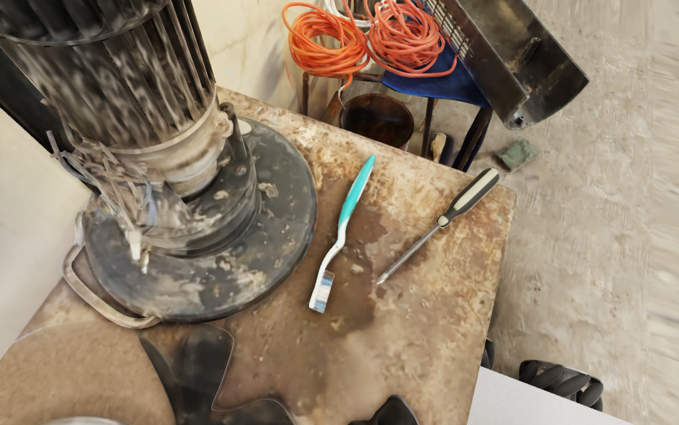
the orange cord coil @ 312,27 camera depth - 30.3 inches
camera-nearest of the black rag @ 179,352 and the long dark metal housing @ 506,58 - the black rag
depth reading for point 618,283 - 46.1 inches
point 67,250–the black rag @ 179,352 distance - 8.7 inches
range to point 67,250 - 17.4 inches
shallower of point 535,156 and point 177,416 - point 177,416
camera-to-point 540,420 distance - 29.3 inches
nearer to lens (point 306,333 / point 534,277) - point 306,333
